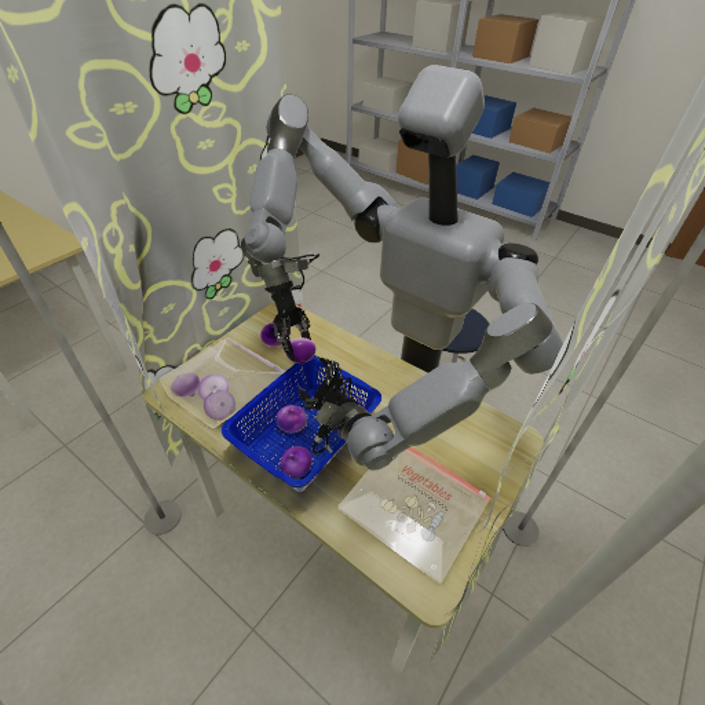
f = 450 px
Input: How far back from the lens is the grey patterned curtain located at 639,276? In centimeters, please.
Output: approximately 68.7 cm
Input: How far back from the lens is the purple onion located at 302,350? In centimeters, please.
Output: approximately 113.2 cm
Input: How far back from the lens is the clear zipper bag located at 434,530? In centimeters, please.
Output: approximately 100.5 cm
